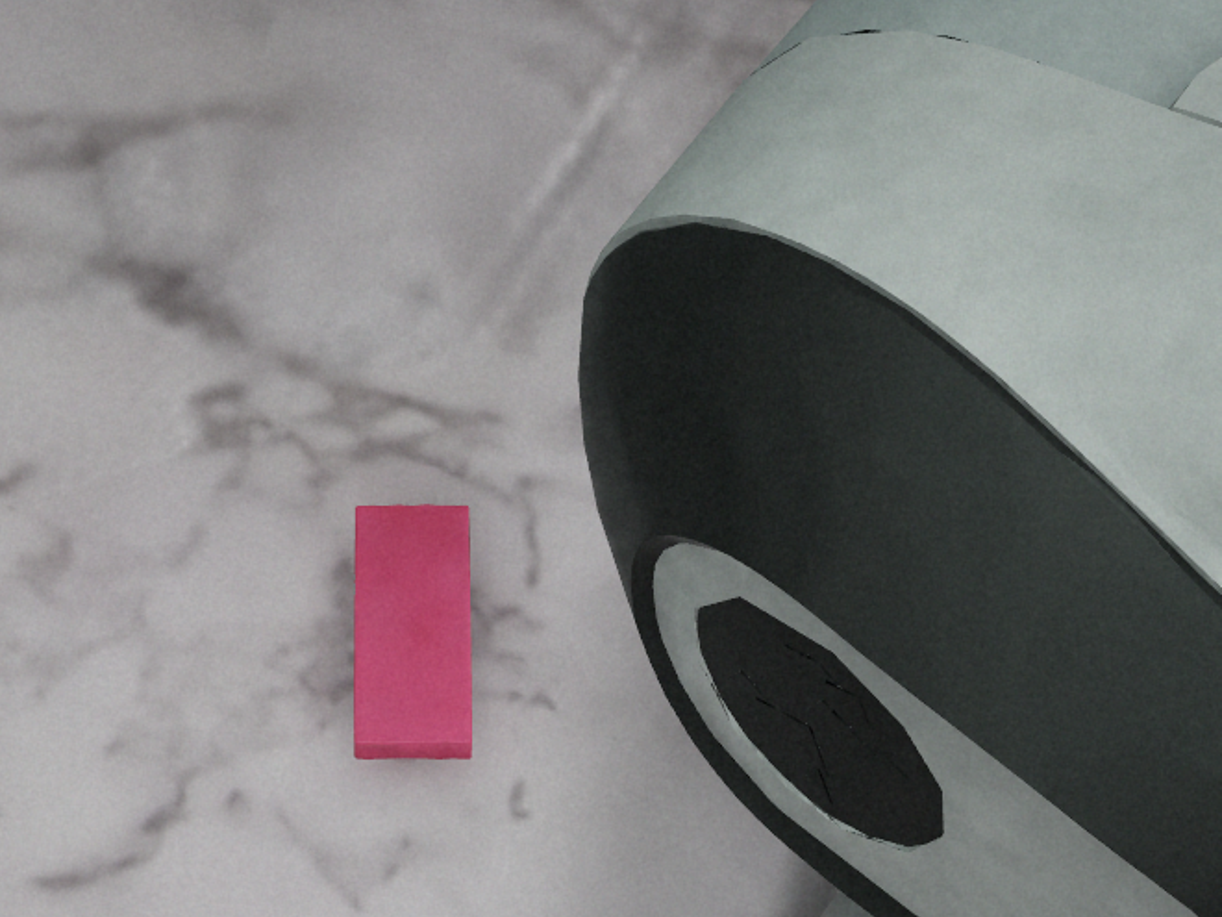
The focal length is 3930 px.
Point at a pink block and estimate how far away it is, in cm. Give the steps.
Location: (423, 686)
Opposite edges: (354, 631), (470, 631)
Span in pixels = 470 - 354 = 116 px
True span ≈ 1.9 cm
Depth = focal length × true span / span in pixels = 3930 × 1.9 / 116 = 64.4 cm
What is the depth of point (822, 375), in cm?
36.4
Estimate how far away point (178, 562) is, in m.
0.65
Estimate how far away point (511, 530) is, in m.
0.65
